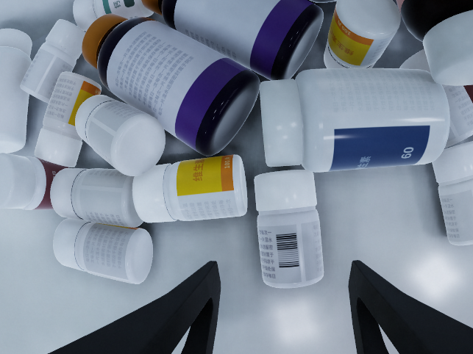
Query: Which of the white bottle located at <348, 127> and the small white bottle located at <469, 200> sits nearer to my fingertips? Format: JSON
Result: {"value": "white bottle"}
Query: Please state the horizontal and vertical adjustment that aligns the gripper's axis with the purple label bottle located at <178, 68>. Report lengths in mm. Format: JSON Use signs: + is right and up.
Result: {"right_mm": -46, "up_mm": 75}
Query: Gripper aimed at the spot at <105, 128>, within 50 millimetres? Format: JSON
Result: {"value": false}
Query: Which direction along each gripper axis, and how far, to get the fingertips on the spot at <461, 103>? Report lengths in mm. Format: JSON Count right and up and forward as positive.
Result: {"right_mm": 94, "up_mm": 63, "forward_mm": 52}
